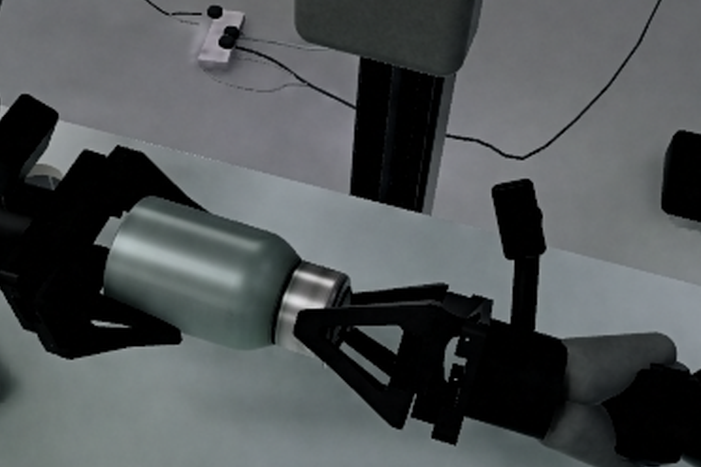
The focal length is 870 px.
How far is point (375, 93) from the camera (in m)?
1.020
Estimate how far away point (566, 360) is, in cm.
46.3
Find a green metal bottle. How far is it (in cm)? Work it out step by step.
Pixel: (151, 275)
Endpoints: (111, 245), (278, 299)
Size in the image = sqrt((278 - 111)^2 + (299 - 245)^2) = 176 px
Real size: about 9.9 cm
Depth = focal length * real size / size in the image = 870 * 9.9 / 176 = 48.9 cm
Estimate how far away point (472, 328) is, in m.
0.438
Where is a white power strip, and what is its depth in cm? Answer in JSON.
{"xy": [215, 44], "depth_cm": 219.6}
